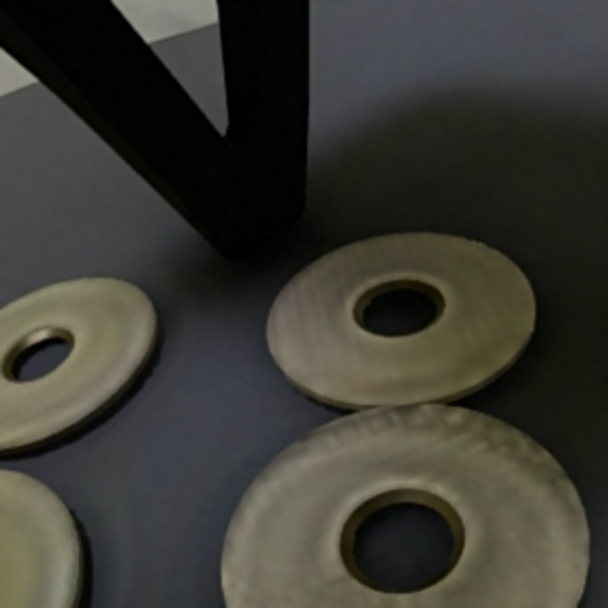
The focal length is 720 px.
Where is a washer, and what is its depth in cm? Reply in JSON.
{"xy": [328, 304], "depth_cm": 8.2}
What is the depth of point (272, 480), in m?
0.065
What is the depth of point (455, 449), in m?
0.063
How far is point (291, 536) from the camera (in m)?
0.060
